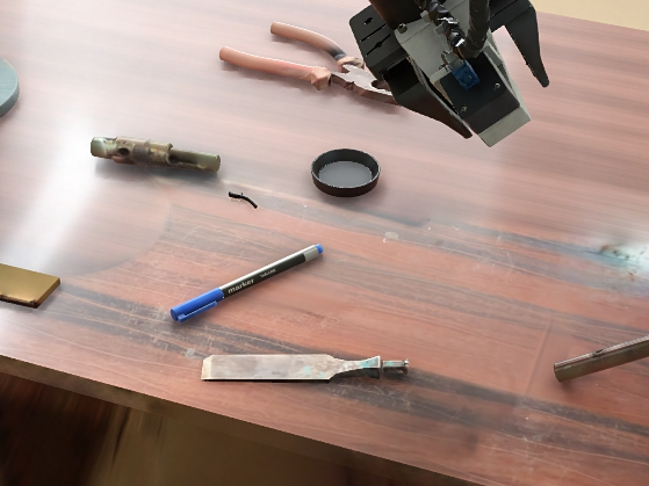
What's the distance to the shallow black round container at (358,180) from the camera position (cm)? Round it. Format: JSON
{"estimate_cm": 113}
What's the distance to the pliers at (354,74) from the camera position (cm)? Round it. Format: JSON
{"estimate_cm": 126}
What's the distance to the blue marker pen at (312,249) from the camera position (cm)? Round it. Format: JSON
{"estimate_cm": 105}
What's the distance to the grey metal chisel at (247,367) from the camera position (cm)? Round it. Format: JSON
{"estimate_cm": 95}
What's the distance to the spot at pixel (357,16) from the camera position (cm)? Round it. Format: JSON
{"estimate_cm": 79}
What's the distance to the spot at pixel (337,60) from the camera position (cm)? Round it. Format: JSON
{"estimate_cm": 129}
